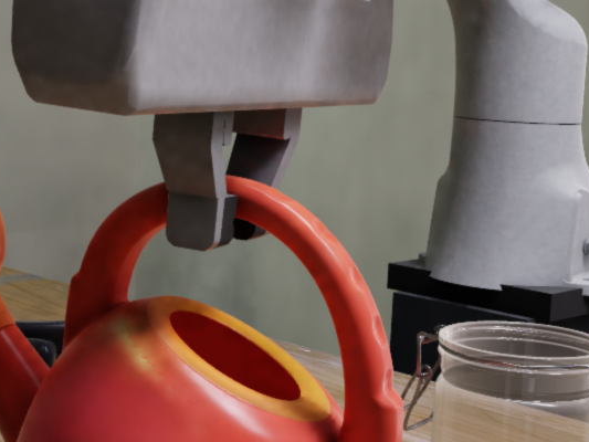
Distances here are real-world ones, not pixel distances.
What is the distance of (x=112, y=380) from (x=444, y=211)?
747 millimetres

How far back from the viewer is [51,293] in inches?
41.77

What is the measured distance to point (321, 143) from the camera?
170.5 centimetres

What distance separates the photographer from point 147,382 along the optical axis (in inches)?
16.28

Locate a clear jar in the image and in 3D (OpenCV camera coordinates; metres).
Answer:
(474, 398), at (0.082, 0.081, 0.594)

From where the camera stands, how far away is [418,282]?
3.764 ft

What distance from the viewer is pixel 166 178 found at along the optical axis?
0.416 metres

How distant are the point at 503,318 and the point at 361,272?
0.720 meters

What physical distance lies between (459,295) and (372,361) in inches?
28.08

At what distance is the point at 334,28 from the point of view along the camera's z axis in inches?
17.89

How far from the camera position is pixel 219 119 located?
15.84 inches

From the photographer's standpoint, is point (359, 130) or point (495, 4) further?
point (359, 130)

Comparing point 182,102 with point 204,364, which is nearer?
point 182,102

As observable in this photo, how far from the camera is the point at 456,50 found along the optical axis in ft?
3.693

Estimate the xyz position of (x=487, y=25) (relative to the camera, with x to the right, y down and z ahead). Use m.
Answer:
(0.161, -0.162, 1.085)

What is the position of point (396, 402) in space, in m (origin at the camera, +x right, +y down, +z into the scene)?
(0.033, 0.059, 0.420)

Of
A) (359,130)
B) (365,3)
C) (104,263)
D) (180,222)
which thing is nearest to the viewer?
(180,222)

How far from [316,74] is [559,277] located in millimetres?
687
